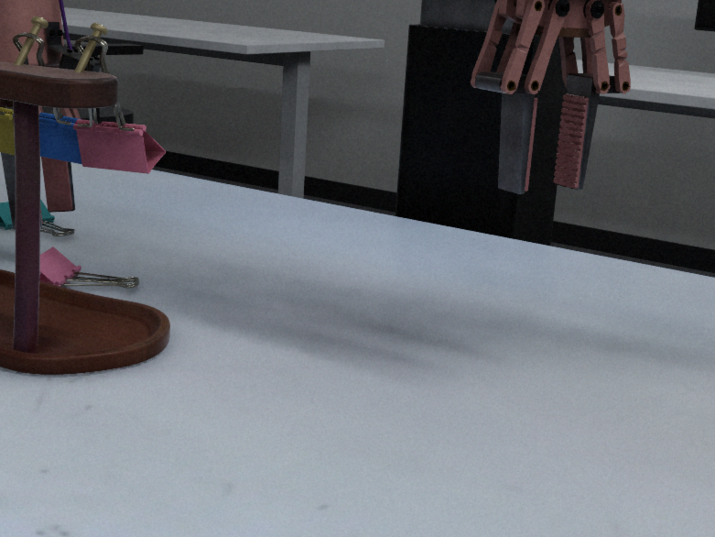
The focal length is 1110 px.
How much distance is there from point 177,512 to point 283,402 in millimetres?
147

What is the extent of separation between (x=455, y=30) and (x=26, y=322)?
2.038 ft

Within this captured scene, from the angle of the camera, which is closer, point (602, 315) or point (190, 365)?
point (190, 365)

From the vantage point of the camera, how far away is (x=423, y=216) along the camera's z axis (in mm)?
1198

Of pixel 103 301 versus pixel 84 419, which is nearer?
pixel 84 419

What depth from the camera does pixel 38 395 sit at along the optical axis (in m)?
0.636

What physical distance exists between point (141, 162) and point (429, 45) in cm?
55.5

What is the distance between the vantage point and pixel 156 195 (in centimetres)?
118.7

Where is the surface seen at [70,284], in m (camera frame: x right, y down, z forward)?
(-0.217, 0.012, 0.843)

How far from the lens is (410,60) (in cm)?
117.2

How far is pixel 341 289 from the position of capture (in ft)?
2.904

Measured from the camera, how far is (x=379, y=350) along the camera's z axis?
2.452 feet

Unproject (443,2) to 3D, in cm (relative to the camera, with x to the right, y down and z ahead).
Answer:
(8.8, -27.2, 114.8)

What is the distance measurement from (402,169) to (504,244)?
18.2cm

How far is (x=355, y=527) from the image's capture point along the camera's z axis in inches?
19.99

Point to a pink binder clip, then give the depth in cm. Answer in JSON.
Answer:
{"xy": [55, 262], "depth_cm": 85.7}

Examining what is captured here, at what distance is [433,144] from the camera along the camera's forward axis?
1175 millimetres

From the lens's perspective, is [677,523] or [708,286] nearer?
[677,523]
